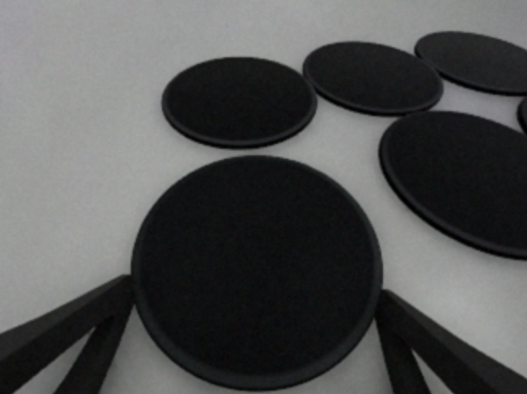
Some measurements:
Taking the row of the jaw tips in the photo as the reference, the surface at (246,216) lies above it.
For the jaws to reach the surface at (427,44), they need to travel 15.3 centimetres to the right, 10.1 centimetres up and 21.6 centimetres forward.
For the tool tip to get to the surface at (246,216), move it 0.6 centimetres to the left, 1.6 centimetres up and 3.4 centimetres forward.
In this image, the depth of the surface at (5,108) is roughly 18.5 centimetres.
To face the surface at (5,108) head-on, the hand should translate 17.7 centimetres to the left and 5.6 centimetres up.
